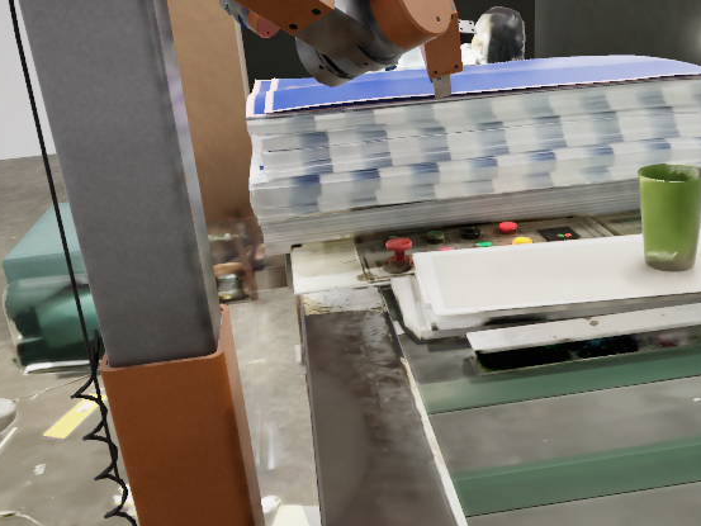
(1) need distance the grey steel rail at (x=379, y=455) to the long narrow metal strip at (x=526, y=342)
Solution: 21.3 cm.
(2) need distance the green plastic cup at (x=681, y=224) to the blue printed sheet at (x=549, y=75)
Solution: 35.7 cm.
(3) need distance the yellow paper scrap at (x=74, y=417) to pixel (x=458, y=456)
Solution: 200.3 cm.
